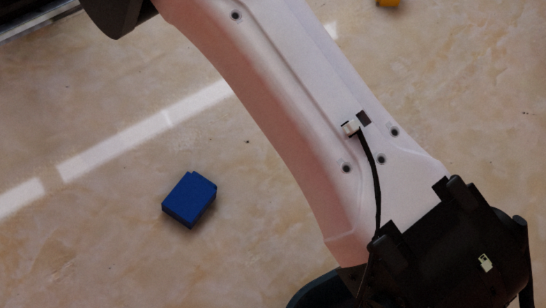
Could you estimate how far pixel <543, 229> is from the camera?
Roughly 27.7 inches from the viewpoint.
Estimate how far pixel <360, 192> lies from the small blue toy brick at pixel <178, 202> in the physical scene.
Looks like 12.6 inches.
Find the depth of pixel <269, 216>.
Depth: 26.9 inches.
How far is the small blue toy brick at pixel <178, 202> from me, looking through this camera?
26.1 inches from the camera.
